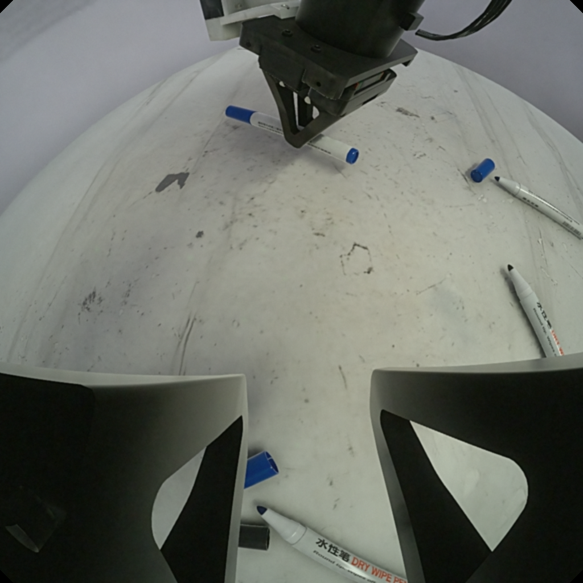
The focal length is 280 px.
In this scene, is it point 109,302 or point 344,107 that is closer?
point 344,107

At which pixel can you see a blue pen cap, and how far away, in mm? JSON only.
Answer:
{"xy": [484, 166], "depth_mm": 190}

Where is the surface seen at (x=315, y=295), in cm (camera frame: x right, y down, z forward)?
(1.4, 0.2, 16.2)

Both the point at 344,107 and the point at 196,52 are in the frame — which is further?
the point at 196,52

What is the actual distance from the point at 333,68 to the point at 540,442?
0.134 metres

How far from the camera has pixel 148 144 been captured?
24.5 centimetres

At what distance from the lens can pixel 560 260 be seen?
0.163 meters

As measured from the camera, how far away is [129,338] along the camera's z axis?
0.156 meters

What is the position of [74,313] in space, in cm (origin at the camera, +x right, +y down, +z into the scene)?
(-16.4, 1.7, 16.5)

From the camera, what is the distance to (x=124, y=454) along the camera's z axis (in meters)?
0.014

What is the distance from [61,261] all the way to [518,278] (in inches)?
14.35

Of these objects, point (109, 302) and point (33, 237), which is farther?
point (33, 237)

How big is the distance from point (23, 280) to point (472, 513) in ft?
1.326

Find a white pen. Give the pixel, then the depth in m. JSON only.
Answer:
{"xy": [523, 287], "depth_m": 0.144}

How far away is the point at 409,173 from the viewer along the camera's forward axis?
20.3 cm

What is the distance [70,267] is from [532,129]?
598 millimetres

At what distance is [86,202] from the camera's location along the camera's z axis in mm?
215

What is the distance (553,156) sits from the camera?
228 mm

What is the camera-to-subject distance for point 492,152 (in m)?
0.220
